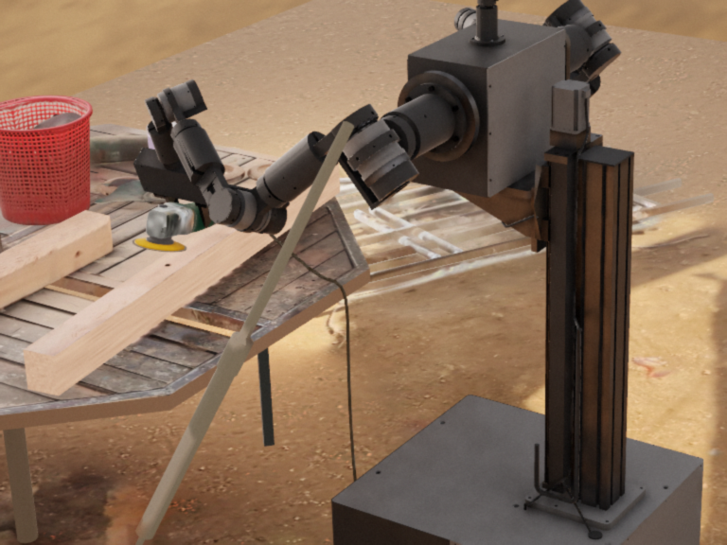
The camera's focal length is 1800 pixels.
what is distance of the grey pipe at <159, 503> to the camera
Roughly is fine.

about 3.2 m

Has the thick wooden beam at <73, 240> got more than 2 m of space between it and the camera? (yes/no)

yes

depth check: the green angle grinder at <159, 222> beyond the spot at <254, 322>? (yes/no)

yes

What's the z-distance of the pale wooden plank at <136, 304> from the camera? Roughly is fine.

about 3.4 m

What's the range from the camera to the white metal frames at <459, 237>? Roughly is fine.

about 5.5 m

